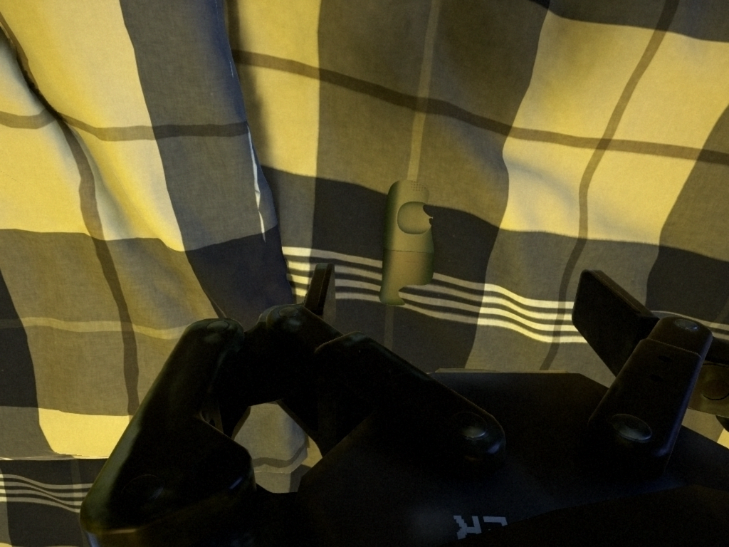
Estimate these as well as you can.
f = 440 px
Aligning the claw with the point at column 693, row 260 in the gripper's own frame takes 24.8 centimeters to the right and 7.3 centimeters down.
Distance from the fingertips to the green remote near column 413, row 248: 19.6 centimeters.
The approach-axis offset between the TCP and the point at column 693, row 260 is 20.7 centimeters.
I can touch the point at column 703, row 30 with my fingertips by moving 19.4 centimeters to the right, 10.1 centimeters up and 19.2 centimeters forward.
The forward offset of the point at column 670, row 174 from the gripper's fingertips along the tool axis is 21.1 centimeters.
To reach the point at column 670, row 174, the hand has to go right.
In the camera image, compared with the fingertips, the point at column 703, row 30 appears higher.
